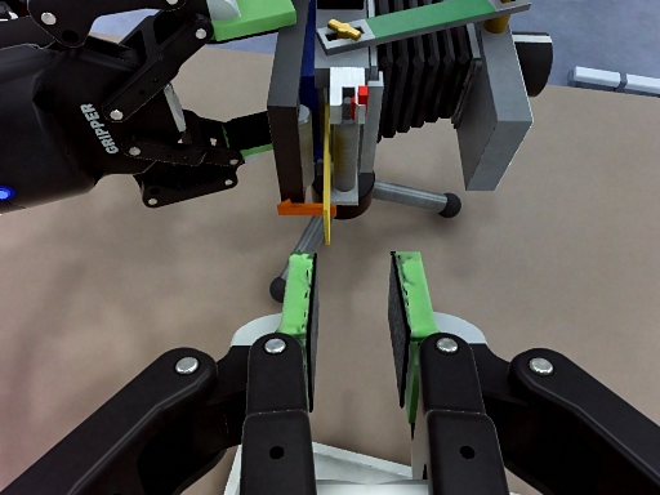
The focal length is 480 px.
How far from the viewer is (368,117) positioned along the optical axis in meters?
0.238

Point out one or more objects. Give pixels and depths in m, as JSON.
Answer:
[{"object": "roller", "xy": [347, 173], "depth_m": 0.241}, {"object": "long green strip", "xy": [471, 13], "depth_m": 0.222}, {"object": "grey rectangular plate", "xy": [486, 154], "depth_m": 0.232}]

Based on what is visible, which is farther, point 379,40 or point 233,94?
point 233,94

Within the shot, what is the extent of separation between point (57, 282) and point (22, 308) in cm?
2.9

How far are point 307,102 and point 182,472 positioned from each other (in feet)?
0.572

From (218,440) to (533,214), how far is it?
1.171 feet

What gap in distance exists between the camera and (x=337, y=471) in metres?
0.302

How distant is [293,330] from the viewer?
114 millimetres

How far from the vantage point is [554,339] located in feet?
1.140

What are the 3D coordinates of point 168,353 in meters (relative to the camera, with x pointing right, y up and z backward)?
(-0.035, -0.023, -0.104)

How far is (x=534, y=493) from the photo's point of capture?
300mm

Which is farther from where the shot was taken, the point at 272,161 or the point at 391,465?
the point at 272,161

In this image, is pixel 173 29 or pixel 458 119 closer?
pixel 173 29

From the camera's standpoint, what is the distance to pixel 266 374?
0.325 feet

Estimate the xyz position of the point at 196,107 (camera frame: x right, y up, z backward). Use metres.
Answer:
(-0.126, 0.132, -0.456)

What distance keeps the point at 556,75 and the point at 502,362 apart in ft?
6.211

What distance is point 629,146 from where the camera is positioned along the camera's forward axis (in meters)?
0.433

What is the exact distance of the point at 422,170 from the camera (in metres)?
0.420
